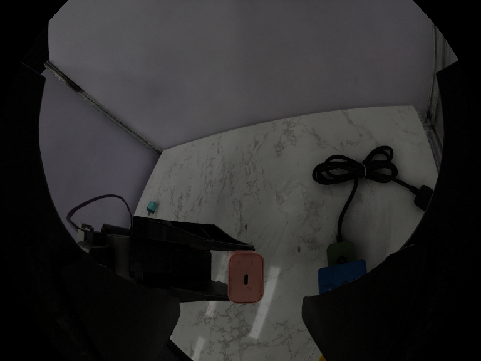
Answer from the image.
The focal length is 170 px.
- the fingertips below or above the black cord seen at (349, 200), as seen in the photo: Below
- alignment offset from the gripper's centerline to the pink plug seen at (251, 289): 9 millimeters right, then 17 millimeters down
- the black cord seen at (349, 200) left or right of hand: Right
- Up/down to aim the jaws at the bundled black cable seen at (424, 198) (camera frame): Up
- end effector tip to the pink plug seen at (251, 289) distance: 41 millimeters
